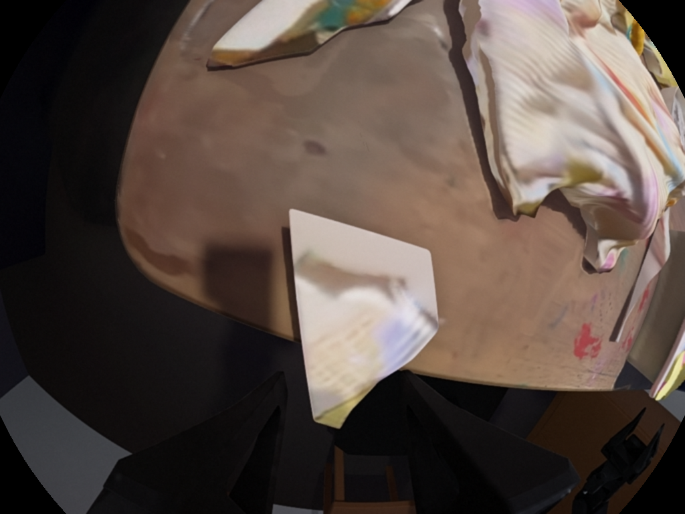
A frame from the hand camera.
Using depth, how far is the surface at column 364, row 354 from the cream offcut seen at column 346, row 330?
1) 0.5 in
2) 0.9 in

1) 0.5 in

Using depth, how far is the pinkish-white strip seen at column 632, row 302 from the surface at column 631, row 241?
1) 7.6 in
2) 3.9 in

2) 3.9 in

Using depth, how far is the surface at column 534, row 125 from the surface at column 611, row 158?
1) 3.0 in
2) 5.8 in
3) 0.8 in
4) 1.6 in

4) 1.6 in

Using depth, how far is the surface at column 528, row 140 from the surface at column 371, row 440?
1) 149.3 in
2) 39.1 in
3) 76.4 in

2) 39.1 in

